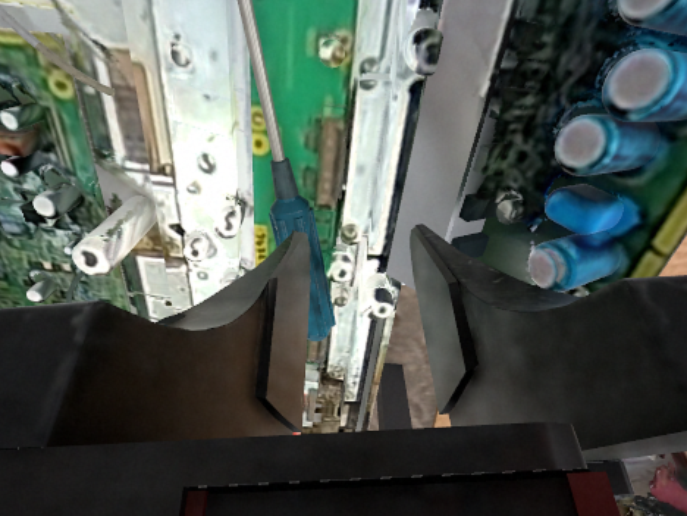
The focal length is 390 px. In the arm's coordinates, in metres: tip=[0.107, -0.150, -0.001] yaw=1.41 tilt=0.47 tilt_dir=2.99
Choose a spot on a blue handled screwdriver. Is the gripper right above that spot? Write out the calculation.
Blue handled screwdriver: pixel (291, 212)
Going straight down, the gripper lands at: (353, 178)
Error right in the picture ≈ -0.030 m
Error up in the picture ≈ -0.011 m
Picture right, in the arm's axes = (cos(yaw), sin(yaw)) = (cos(1.41), sin(1.41)) = (0.160, 0.987)
Picture up, in the arm's axes = (-sin(yaw), cos(yaw)) = (-0.987, 0.160)
Move = error right * picture right + error up * picture up = -0.030 * (0.160, 0.987) + (-0.011) * (-0.987, 0.160) = (0.006, -0.031) m
New position = tip + move = (0.107, -0.150) + (0.006, -0.031) = (0.113, -0.181) m
Length of the move = sqrt(0.006^2 + (-0.031)^2) = 0.032 m
Lined up (within 0.02 m)? 0.032 >= 0.02, so no
